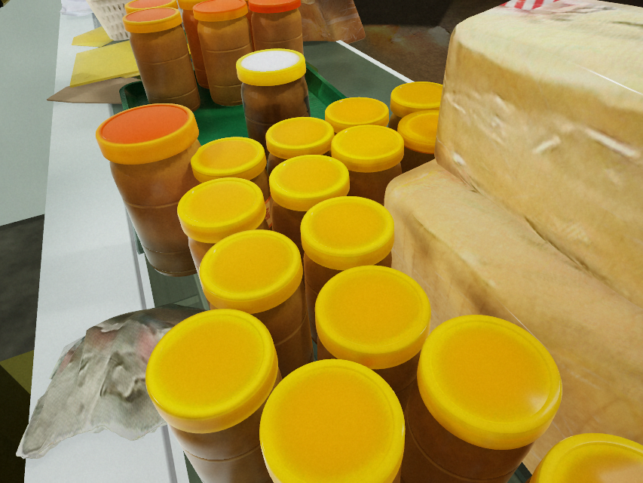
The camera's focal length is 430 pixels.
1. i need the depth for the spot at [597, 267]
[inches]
8.9
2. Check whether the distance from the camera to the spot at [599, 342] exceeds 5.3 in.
yep
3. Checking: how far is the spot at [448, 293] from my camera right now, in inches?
10.7
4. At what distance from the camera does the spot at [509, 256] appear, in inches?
9.8
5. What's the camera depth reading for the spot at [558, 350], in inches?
7.9
